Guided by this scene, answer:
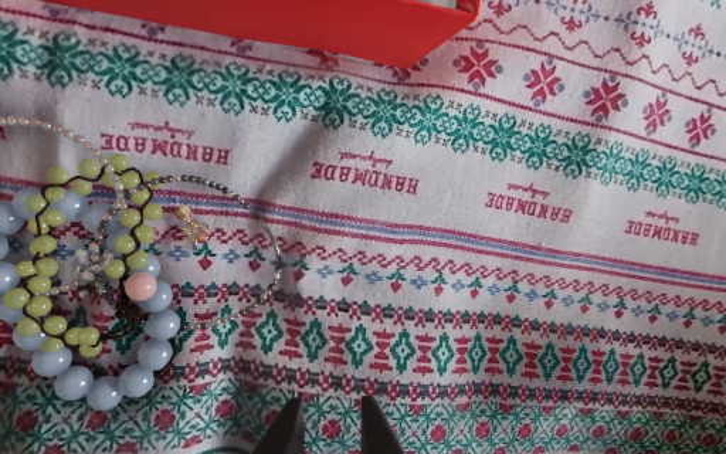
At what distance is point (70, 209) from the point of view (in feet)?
0.47

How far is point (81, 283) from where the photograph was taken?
148 millimetres

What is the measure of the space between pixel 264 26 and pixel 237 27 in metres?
0.01

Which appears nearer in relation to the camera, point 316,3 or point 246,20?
point 316,3

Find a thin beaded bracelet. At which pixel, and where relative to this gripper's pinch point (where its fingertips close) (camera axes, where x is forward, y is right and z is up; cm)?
(85, 264), offset (4.1, -8.7, 3.3)

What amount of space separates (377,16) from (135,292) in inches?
4.55

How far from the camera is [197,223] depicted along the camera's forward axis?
16.0 cm

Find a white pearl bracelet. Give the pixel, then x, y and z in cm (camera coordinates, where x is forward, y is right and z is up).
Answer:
(102, 161), at (14.1, -8.7, 2.2)

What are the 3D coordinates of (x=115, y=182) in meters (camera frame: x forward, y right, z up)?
(0.144, -0.084, 0.015)

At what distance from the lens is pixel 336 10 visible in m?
0.12

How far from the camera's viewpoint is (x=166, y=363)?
0.15 metres

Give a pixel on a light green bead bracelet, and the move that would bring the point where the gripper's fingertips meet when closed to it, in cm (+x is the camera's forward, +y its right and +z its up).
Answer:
(36,275), offset (4.3, -10.5, 2.9)

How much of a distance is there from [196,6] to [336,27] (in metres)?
0.04

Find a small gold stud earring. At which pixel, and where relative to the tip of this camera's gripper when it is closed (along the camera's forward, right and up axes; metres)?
[183,209], offset (0.050, -0.057, 0.052)

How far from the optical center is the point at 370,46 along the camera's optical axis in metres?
0.14

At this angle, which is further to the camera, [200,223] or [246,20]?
[200,223]

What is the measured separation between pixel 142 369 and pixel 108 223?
0.05 m

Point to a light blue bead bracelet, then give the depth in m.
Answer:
(142, 382), 0.150 m

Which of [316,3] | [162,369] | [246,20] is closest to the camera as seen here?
[316,3]

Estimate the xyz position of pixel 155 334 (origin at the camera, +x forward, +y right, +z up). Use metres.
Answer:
(0.150, -0.074, -0.038)

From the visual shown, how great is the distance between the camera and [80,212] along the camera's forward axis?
14.5 centimetres

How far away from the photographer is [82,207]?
0.14 m
